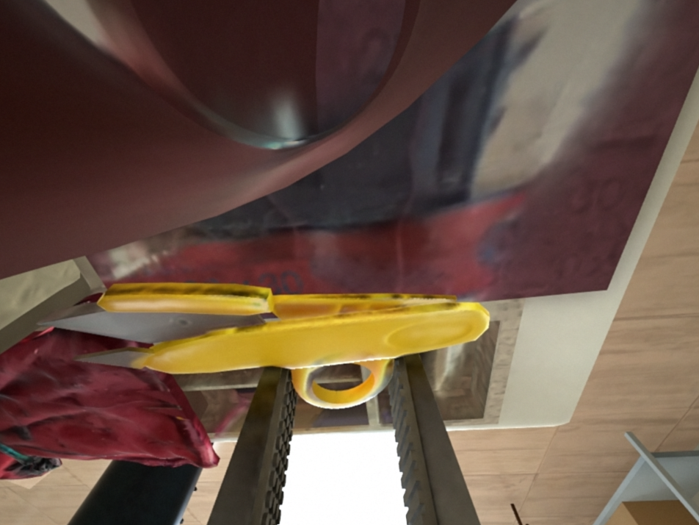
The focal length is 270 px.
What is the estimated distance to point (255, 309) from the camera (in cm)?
6.9

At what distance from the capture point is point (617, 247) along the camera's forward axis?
10.2 centimetres

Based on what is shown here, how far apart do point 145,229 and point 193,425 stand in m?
0.182

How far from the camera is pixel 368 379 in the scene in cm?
10.2

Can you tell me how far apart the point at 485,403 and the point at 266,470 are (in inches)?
5.18

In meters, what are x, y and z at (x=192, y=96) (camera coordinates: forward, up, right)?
(0.081, 0.048, -0.046)

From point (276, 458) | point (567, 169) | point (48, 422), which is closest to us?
point (276, 458)

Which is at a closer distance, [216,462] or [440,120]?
[440,120]

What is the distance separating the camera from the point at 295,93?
0.081 m

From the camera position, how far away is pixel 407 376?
3.37 inches

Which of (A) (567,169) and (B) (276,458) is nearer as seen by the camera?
(B) (276,458)

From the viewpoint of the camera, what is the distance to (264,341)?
76 mm

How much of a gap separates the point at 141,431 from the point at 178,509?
0.463m

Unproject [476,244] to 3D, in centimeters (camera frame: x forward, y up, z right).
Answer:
(10.2, 0.6, 4.6)

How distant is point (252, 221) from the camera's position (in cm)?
10.0

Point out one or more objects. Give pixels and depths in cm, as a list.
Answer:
- yellow thread snips [317, 326]: 7.7 cm

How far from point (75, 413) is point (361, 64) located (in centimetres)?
21.1

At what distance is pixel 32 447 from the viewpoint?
15.7cm
